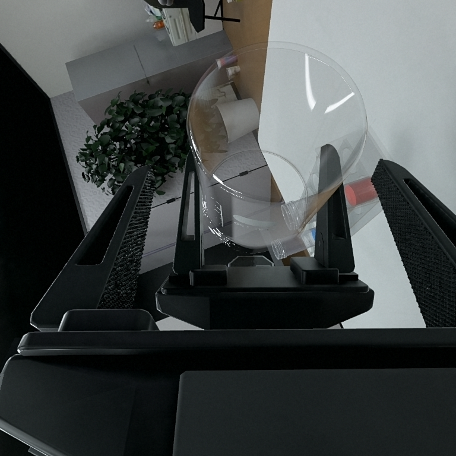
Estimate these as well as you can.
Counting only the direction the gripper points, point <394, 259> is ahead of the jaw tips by 10.8 centimeters.
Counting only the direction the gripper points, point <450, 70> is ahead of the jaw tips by 12.3 centimeters.
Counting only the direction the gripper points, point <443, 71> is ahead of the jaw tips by 12.9 centimeters.
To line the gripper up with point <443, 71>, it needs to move 14.4 centimeters right.
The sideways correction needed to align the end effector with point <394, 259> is 19.5 centimeters right.
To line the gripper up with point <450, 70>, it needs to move 14.5 centimeters right.
